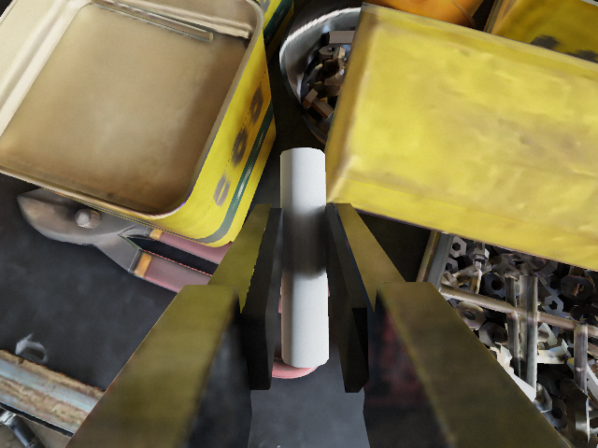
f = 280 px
### Pick the nearer of the spot at [390, 17] and the spot at [213, 260].
spot at [390, 17]

### How far away does the white chalk stick at [309, 286] sit from the point where this was shot? Use centimetres.
7.0

### Work out how far the yellow square tin at [238, 172] is from the camera's viewpoint. Use centimetres.
18.4

### Give the depth of the spot at [348, 360] relative to the camera. Use centimetres.
4.0

### depth of the spot at [246, 59]
Use centimetres.
14.1

### distance from camera to the spot at [259, 56]? Use centimetres.
15.7

